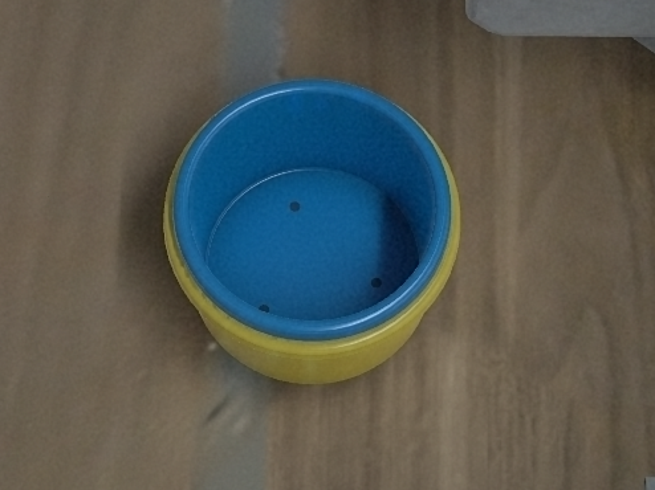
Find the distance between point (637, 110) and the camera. 1111 millimeters
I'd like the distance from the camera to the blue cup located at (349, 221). 1090 millimeters
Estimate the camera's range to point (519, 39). 1119 millimeters
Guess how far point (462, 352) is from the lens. 1082 millimeters
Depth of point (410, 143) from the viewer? 1054 millimeters
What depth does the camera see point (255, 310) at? 1031 millimeters
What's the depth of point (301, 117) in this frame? 1069 millimeters
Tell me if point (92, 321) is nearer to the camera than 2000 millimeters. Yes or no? yes
